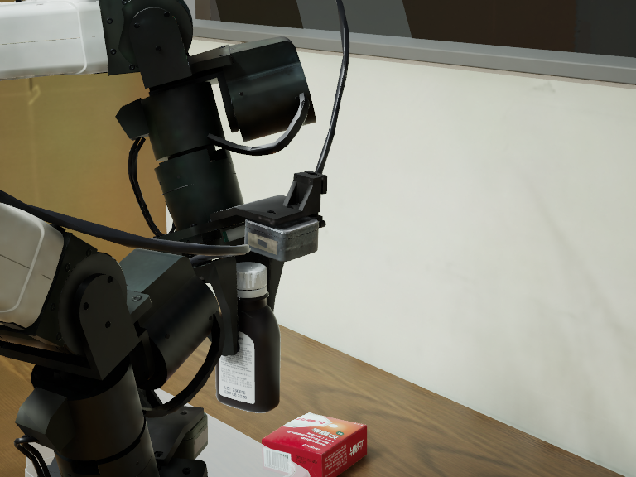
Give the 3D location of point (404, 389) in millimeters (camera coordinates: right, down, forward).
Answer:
(97, 170, 1415)

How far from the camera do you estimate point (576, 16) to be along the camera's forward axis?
1.199 m

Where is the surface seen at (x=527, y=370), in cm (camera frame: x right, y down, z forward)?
(21.3, 13.4, 127.5)

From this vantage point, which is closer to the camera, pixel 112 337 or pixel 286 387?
pixel 112 337

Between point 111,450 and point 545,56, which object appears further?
point 545,56

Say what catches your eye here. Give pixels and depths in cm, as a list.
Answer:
- dark bottle [261,361]: 95.1 cm

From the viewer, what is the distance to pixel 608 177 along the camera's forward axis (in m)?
1.151

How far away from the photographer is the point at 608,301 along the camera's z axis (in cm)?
117.3

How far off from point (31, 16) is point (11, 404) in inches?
23.41

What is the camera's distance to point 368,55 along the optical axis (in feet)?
4.624

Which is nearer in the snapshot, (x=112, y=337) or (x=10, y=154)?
(x=112, y=337)

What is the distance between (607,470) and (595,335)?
5.13 inches

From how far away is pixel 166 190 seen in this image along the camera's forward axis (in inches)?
37.53

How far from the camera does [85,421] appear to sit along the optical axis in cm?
70.7

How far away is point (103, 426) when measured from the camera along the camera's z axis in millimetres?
712

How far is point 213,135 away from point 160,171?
0.164ft

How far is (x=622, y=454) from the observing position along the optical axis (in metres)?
1.186

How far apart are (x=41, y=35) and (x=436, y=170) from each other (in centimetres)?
54.8
